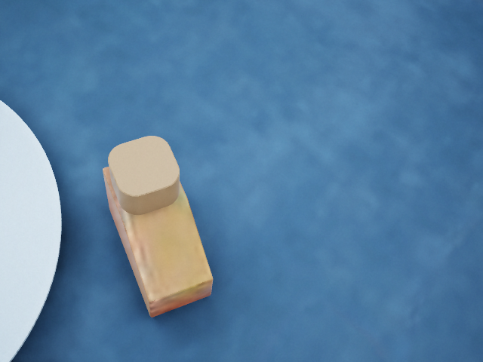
### How long is the orange block at pixel 146,223 from one end to the other? Use centimetres.
8.0 centimetres

### please estimate depth for the orange block at pixel 146,223
Use centimetres.
29.4 centimetres

